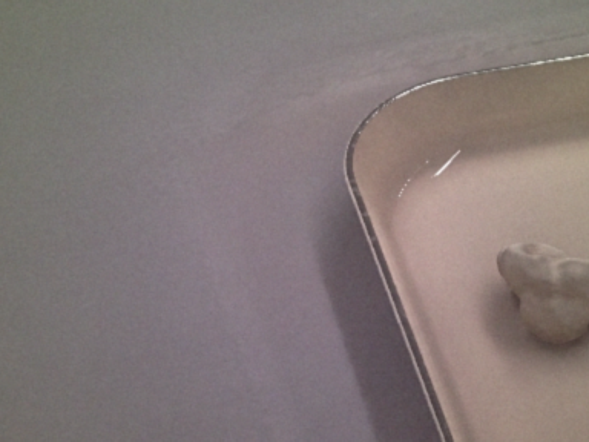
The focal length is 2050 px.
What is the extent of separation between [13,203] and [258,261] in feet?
0.19

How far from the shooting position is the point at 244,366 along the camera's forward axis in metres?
0.39

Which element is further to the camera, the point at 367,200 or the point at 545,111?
the point at 545,111

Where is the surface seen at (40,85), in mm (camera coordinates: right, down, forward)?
(-58, -31, 472)

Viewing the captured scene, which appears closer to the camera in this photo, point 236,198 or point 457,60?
point 236,198

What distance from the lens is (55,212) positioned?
1.424 ft

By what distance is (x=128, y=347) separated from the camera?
0.40 metres

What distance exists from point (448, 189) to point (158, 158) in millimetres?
65

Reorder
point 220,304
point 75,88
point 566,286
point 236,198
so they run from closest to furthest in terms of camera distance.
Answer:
1. point 566,286
2. point 220,304
3. point 236,198
4. point 75,88

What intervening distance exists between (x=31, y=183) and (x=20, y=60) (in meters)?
0.05

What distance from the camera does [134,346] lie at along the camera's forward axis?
399 millimetres

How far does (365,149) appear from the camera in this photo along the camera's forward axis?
1.375 ft

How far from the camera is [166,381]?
1.282 feet

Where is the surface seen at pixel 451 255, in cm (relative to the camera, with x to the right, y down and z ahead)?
(3.2, 0.7, 41.1)

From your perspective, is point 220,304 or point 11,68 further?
point 11,68

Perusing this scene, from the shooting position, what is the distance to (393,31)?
481 millimetres

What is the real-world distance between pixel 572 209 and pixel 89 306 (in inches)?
3.95

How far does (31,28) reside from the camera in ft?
1.61

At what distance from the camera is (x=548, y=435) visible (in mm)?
369

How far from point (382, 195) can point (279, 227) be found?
22 mm

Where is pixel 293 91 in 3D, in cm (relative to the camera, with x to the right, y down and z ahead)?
(0.0, -2.9, 46.4)

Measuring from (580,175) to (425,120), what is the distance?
3.4 centimetres

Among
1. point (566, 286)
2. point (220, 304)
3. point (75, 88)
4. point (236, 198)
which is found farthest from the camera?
point (75, 88)
